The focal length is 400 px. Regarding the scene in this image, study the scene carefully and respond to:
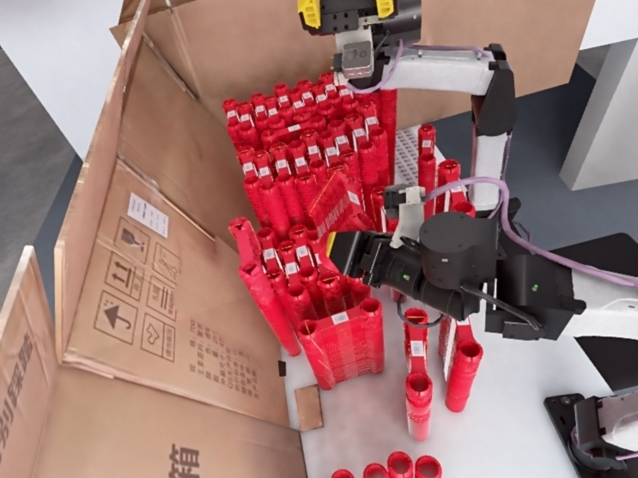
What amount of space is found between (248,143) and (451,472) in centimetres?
79.5

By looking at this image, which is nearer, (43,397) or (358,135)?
(43,397)

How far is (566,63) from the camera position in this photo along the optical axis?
1416 millimetres

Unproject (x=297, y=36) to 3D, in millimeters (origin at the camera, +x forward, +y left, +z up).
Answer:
(1144, 64, 551)

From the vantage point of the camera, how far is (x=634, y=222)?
194.1cm

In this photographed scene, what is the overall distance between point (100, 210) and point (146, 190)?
148 millimetres

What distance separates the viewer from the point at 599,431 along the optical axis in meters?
0.586

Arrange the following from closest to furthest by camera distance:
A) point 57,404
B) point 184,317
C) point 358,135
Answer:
point 57,404, point 184,317, point 358,135

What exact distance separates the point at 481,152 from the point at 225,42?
73.1 cm

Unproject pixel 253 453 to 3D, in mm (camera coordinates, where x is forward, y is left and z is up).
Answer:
(632, 109, -355)

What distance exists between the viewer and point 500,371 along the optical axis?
821mm

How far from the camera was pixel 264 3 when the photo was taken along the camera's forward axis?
3.515 feet

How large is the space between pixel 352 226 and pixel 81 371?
381 mm

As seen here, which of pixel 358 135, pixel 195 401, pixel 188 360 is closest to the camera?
pixel 195 401

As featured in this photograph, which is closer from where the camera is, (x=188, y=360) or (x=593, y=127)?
(x=188, y=360)

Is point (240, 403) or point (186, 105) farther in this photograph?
point (186, 105)

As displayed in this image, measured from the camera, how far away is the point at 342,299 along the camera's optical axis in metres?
0.767

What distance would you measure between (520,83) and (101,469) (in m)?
1.560

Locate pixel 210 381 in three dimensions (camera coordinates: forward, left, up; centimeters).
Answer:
(64.8, 18.3, -24.1)

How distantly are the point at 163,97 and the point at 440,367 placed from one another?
883 millimetres

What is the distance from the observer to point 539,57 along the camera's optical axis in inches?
54.27

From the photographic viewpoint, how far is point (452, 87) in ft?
2.407

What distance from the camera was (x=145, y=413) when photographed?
497 millimetres
